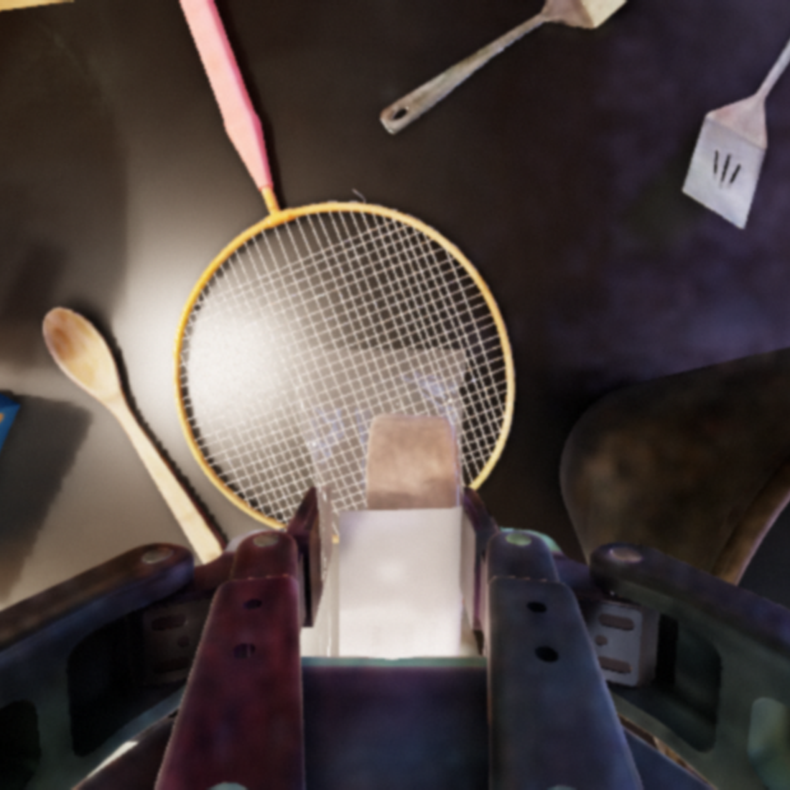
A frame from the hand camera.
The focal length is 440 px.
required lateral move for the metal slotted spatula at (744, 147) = right
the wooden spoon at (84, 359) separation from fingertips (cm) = 38
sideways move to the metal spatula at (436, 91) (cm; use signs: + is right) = 4
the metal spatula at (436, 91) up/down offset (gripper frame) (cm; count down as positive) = -26
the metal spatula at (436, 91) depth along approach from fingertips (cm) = 26
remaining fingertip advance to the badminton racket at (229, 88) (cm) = 25
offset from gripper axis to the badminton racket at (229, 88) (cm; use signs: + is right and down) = -13, -25
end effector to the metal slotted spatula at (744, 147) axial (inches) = 10
